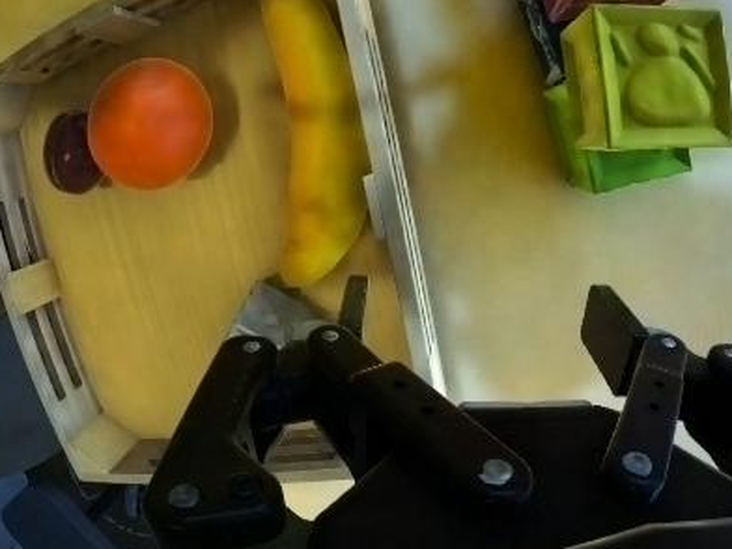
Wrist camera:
the yellow green block at (624, 58)-the yellow banana at (316, 71) closer to camera: The yellow green block
the point at (325, 359) depth: 111 mm
the point at (617, 28) observed depth: 146 mm
nearer of the point at (45, 197) and the round reddish fruit at (131, 135): The round reddish fruit at (131, 135)
